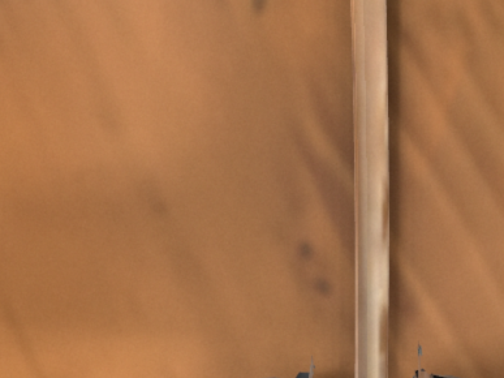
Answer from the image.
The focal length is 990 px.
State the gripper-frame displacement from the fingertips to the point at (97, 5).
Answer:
46 mm to the left, 56 mm up, 16 mm forward
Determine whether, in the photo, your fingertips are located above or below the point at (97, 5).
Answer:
below
